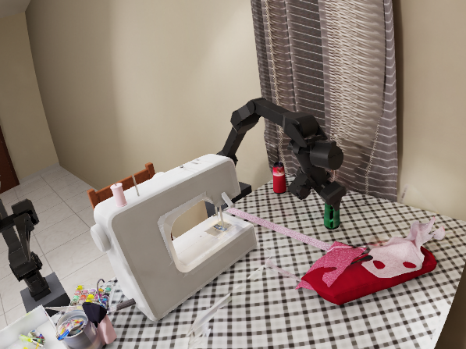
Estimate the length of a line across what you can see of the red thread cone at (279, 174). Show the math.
Real span ≈ 11.9 cm
Endpoints: (279, 161), (279, 194)
Apparent span = 194 − 161 = 33 px
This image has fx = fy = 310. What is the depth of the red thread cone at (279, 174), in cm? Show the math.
Depth = focal length × real span / apparent span = 310 × 11.9 / 33 = 111.8 cm
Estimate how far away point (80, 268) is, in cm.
207.6
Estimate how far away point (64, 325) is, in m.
0.549
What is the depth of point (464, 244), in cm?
74.5
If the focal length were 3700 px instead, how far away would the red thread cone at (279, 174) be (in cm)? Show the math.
Depth = focal length × real span / apparent span = 3700 × 11.9 / 33 = 1334.2 cm
